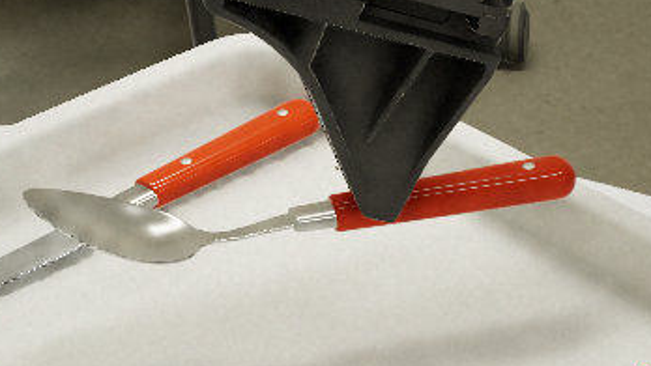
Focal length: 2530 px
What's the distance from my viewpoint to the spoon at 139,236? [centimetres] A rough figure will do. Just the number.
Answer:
86
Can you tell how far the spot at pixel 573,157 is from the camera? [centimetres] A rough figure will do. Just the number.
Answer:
242
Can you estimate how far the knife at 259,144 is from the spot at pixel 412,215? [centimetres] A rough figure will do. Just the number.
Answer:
13
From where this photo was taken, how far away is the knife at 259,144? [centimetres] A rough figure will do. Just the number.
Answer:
98
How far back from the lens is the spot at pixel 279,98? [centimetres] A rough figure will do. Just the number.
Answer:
102
